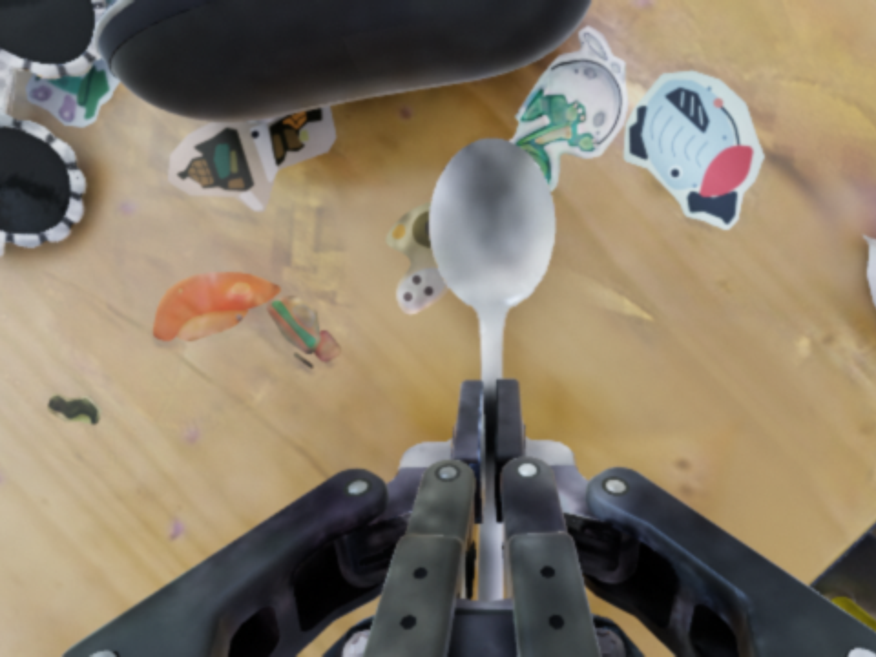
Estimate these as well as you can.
To be aimed dead at the sunglasses located at (x=22, y=176), I should move in my camera view up.
The off-center distance of the sunglasses located at (x=22, y=176) from the gripper centerline is 174 mm to the left.
The axial distance from the jaws to the sunglasses located at (x=22, y=176) is 65 mm.
